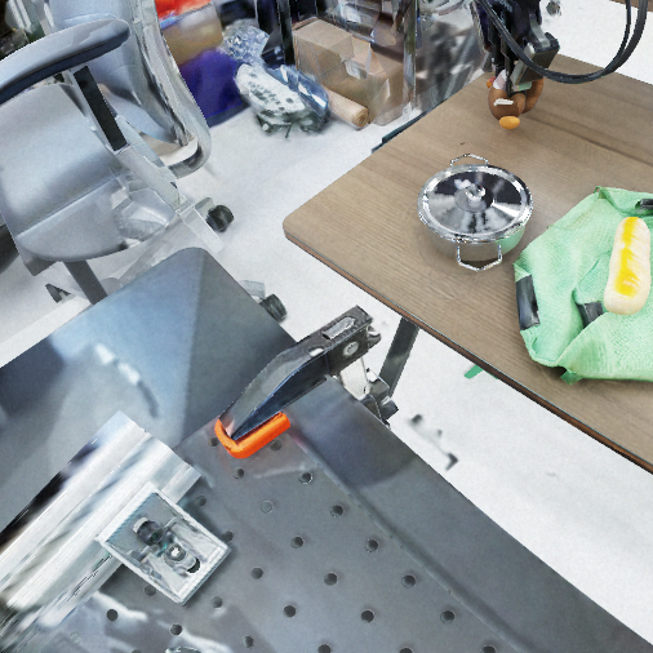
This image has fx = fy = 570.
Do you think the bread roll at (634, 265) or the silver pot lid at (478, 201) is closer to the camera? The bread roll, by the look of it.
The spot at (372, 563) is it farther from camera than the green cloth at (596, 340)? no
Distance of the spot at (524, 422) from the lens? Somewhere near 1.105 metres.
